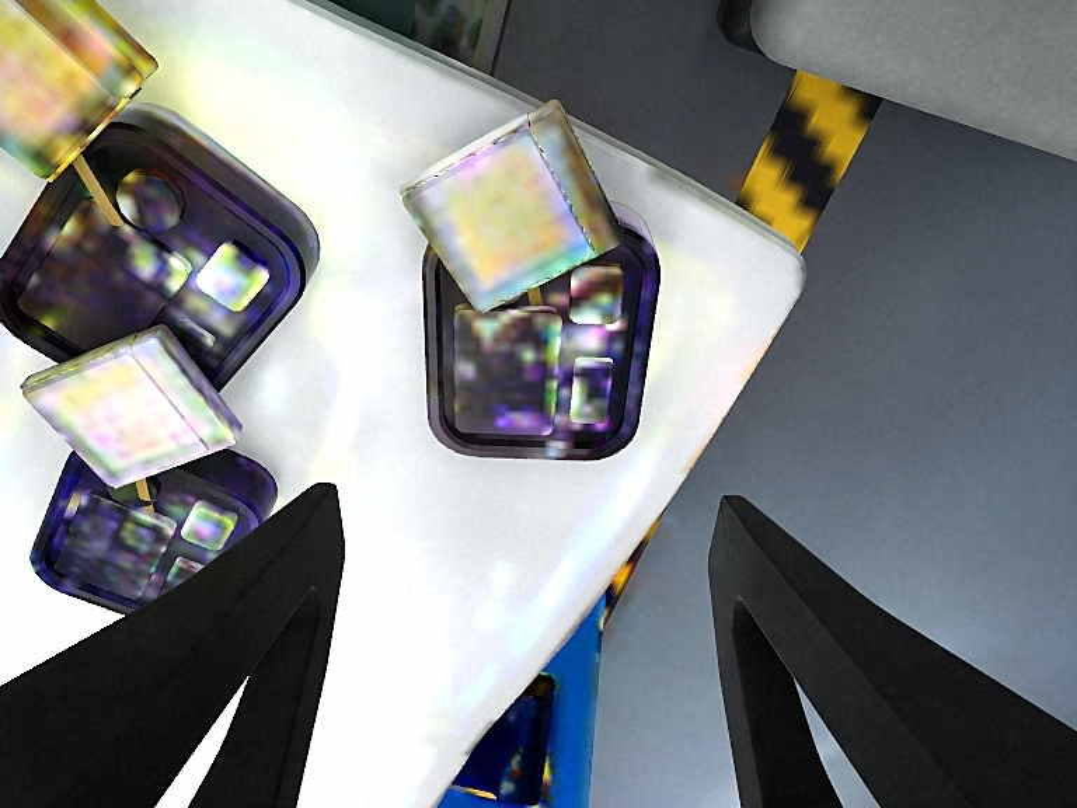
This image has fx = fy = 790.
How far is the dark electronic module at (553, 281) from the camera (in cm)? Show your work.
Real size ≈ 4.0 cm
Endpoints: (423, 298), (660, 269)
Size in the image = sqrt((660 - 423)^2 + (298 - 269)^2) = 239 px
Depth = focal length * real size / size in the image = 790 * 4.0 / 239 = 13.2 cm
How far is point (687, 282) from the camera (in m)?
0.15
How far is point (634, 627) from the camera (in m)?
1.33
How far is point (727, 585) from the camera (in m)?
0.11
